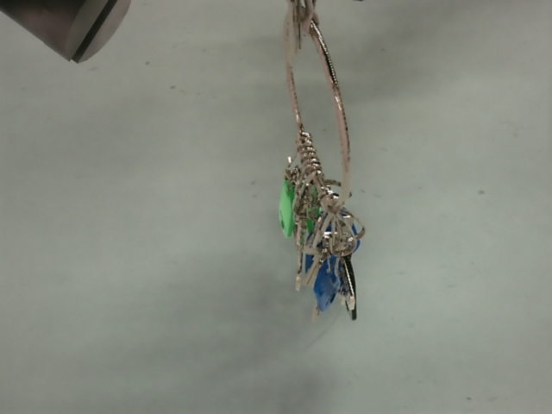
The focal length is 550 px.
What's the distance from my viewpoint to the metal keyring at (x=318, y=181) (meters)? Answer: 0.253
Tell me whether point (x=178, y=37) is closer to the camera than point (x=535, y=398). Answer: no
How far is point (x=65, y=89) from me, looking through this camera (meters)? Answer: 0.497
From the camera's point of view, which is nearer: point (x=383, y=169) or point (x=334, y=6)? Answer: point (x=383, y=169)
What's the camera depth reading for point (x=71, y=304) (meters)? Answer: 0.354
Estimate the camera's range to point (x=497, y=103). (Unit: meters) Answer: 0.448
